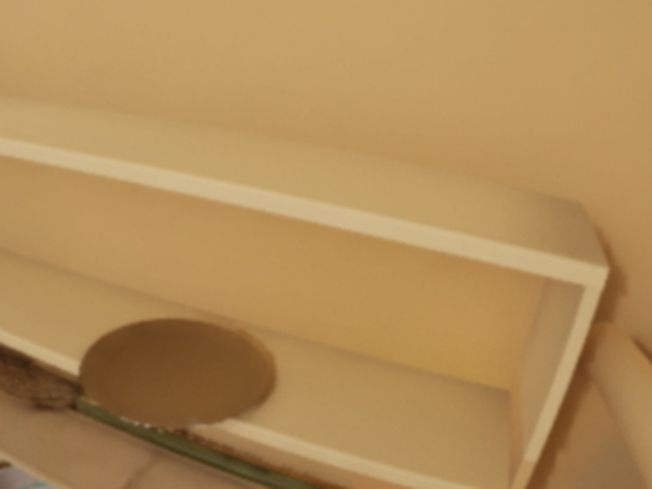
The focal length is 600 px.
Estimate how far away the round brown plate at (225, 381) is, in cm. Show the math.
Physical size ≈ 25.4 cm
Opposite edges: (79, 374), (268, 374)
Size in pixels = 268 - 79 = 189 px
Depth = focal length * physical size / size in pixels = 600 * 25.4 / 189 = 80.6 cm
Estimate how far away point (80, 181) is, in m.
0.953
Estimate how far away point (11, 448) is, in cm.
96.1
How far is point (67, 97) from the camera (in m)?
0.905
